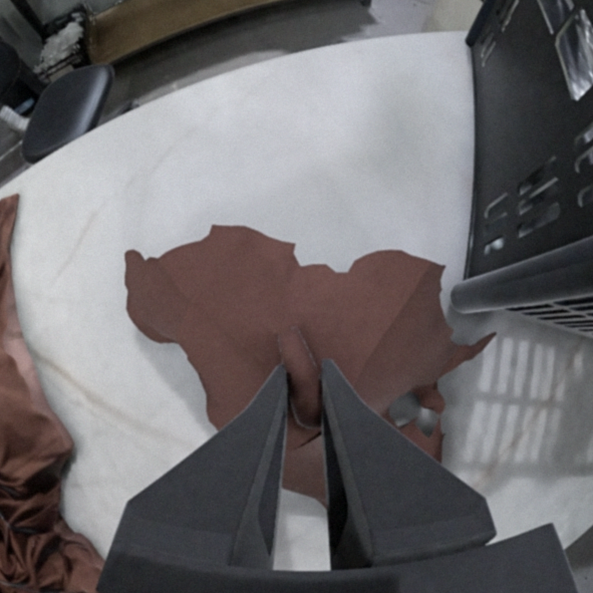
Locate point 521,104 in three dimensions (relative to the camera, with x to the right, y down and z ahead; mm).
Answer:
(141, -115, 144)

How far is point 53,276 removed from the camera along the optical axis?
0.211 meters

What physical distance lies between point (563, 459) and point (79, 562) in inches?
16.70

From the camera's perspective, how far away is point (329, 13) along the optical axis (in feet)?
4.096

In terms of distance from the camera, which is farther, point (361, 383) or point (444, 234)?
point (444, 234)

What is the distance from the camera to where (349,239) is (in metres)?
0.212

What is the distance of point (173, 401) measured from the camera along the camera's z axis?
20.3cm

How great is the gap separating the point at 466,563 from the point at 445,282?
0.655 feet

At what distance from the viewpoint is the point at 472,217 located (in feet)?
0.683

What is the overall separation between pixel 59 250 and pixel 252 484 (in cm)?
25.3

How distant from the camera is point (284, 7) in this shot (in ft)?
4.120

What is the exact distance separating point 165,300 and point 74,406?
0.143 metres

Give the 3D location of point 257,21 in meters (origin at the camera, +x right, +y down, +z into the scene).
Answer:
(-0.197, -1.393, 1.245)

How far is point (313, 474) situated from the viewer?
0.143 meters

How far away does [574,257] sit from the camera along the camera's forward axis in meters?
0.091

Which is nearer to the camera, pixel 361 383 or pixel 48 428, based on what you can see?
pixel 361 383

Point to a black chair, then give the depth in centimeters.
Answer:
(73, 110), 80.0 centimeters
